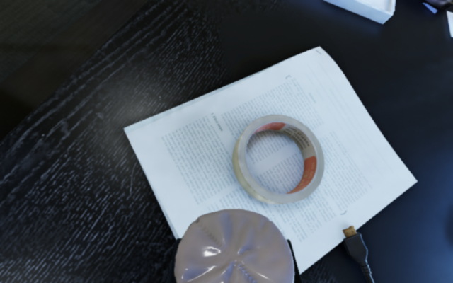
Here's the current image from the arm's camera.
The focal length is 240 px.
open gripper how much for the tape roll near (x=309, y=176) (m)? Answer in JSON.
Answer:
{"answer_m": 0.098}
